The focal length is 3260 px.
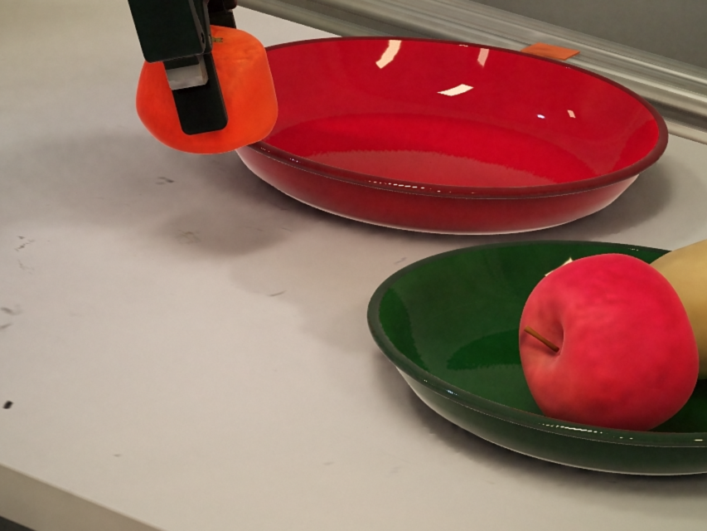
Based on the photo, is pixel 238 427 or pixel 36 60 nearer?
pixel 238 427

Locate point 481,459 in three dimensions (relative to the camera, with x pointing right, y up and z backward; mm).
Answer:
(55, -83, -1396)

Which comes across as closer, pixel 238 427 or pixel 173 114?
pixel 238 427

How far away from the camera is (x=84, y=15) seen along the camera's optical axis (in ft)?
6.382

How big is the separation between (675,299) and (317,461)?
0.168m

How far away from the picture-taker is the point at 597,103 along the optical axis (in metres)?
1.792

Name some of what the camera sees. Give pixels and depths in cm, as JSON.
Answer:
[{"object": "red round fruit", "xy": [587, 316], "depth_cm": 136.9}, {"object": "red plate", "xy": [333, 127], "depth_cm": 178.5}]

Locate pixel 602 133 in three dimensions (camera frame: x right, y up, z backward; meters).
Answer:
(0.136, 0.072, -1.779)

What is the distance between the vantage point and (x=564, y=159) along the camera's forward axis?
1770mm

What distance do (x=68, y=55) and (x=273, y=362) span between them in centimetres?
44.7

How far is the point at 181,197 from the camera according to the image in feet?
5.465

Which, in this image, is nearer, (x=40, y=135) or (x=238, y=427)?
(x=238, y=427)

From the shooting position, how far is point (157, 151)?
172.9 centimetres

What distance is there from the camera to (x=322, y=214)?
5.448 feet

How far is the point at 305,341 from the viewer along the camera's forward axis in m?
1.501

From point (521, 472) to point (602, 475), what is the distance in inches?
1.37

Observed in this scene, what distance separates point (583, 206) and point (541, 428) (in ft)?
1.027

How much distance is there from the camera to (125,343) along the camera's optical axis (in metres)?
1.481
